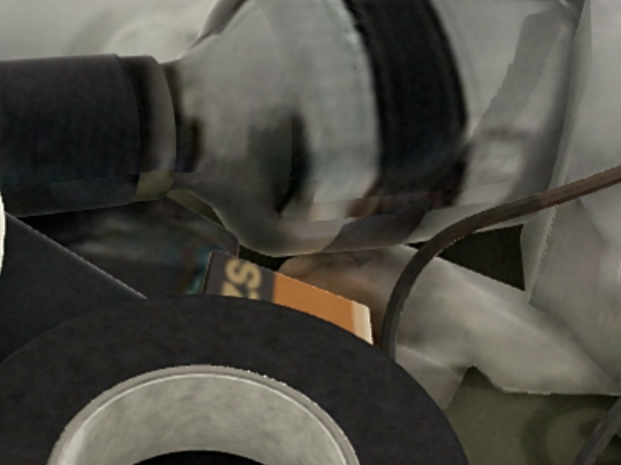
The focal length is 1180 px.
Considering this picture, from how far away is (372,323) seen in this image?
292 mm

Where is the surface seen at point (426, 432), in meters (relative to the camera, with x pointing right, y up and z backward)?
(0.018, -0.031, -0.184)

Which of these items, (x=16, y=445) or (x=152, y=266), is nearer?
(x=16, y=445)

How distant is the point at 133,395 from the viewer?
18.6cm

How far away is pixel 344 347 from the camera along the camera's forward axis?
0.197 metres

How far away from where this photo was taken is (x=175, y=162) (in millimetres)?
276

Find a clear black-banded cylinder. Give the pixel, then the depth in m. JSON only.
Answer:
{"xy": [303, 149], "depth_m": 0.270}

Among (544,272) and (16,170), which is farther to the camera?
(544,272)

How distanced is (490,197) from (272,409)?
0.125m

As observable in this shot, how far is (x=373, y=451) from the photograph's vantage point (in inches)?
7.10

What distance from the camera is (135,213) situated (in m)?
0.288

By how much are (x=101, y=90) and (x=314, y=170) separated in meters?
0.052

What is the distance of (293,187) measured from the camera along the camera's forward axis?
0.900 ft

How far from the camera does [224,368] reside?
0.190 metres

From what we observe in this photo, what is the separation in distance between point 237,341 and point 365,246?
113mm

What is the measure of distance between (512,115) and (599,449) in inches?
3.19

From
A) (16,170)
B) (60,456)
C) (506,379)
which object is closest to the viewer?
(60,456)

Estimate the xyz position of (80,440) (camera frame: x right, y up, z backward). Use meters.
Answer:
(-0.035, -0.032, -0.180)
